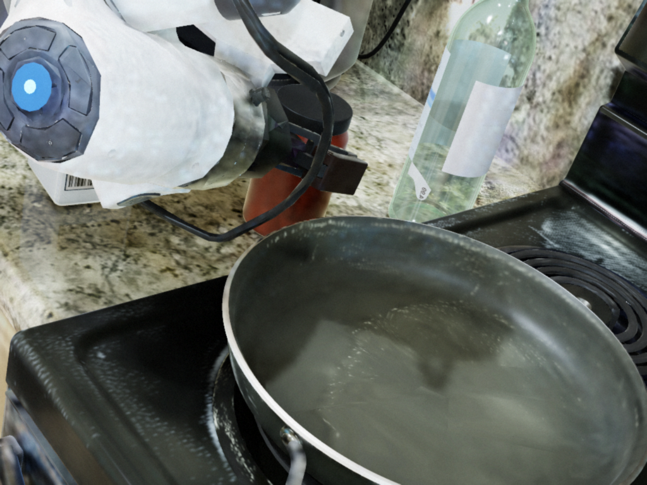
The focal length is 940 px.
Between the spot at pixel (196, 349) and the clear bottle at (460, 110), the distance is fourteen inches.
Looking at the clear bottle at (460, 110) and the spot at pixel (95, 356), the camera sits closer to the spot at pixel (95, 356).
The distance separating the spot at pixel (338, 323) and the spot at pixel (95, 356) is roughly six inches.
The spot at pixel (101, 82) and the spot at pixel (512, 309) sit about fourteen inches from each other.
The depth of the spot at pixel (338, 323) is twenty-five inches.
